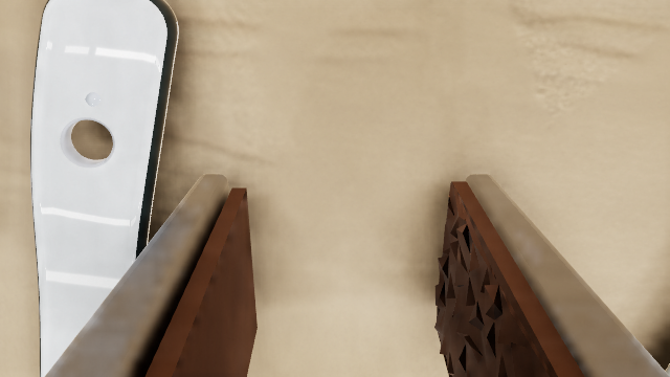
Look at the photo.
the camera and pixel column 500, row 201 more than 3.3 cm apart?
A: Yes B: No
A: Yes

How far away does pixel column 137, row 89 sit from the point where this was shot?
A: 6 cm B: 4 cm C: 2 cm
A: 6 cm

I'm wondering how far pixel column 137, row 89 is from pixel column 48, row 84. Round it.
1 cm

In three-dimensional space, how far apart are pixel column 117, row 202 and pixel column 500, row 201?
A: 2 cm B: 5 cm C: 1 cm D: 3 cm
B: 5 cm

